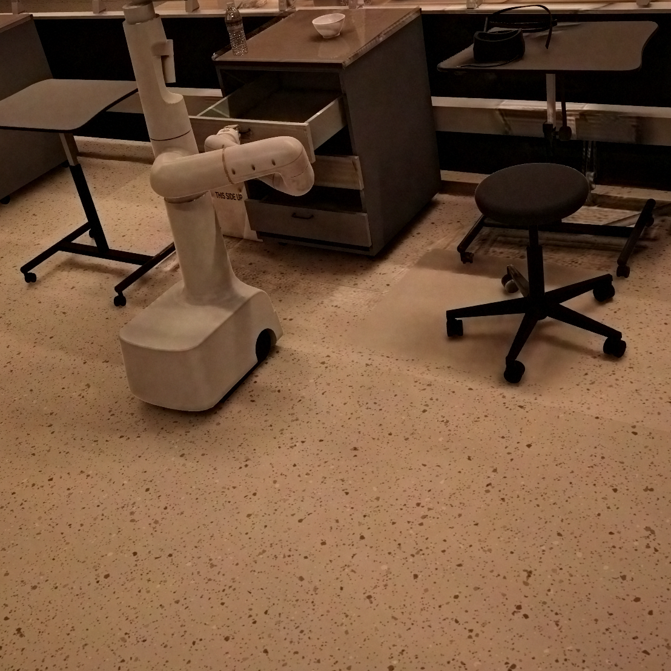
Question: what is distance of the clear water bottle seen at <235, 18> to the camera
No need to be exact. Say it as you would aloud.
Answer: twelve feet

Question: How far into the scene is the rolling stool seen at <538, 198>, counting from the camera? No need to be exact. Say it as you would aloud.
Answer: nine feet

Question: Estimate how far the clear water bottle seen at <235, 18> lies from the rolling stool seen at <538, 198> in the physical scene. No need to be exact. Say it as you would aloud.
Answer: five feet

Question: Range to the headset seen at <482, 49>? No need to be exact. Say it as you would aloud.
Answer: eleven feet

